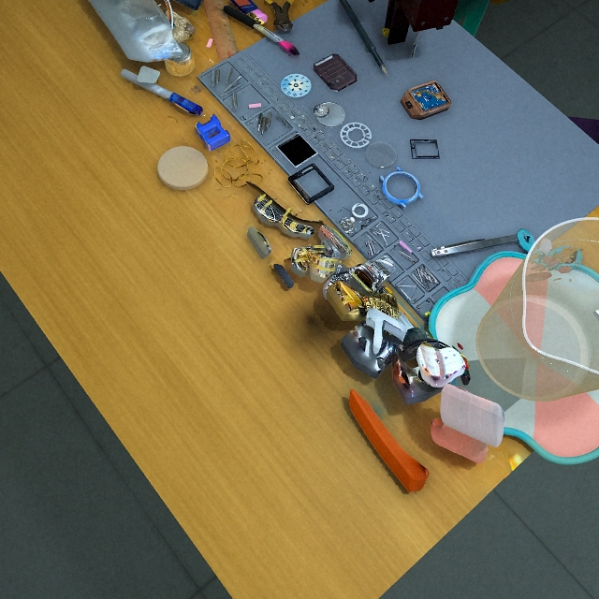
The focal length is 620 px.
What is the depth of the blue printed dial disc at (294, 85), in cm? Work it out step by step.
Real size ~ 3.6 cm
Endpoints: (280, 85), (310, 85)
Size in the image = 310 - 280 = 30 px
Distance from the camera = focal length * real size / size in the image = 620 * 3.6 / 30 = 74.4 cm
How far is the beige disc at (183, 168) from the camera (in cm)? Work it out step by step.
Real size ~ 5.6 cm
Endpoints: (157, 168), (207, 168)
Size in the image = 207 - 157 = 50 px
Distance from the camera = focal length * real size / size in the image = 620 * 5.6 / 50 = 69.4 cm
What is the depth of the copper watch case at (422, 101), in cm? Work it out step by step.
Real size ~ 5.3 cm
Endpoints: (404, 108), (445, 93)
Size in the image = sqrt((445 - 404)**2 + (108 - 93)**2) = 44 px
Distance from the camera = focal length * real size / size in the image = 620 * 5.3 / 44 = 74.7 cm
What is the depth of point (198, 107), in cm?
72.2
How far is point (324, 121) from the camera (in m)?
0.730
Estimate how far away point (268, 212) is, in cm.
66.4
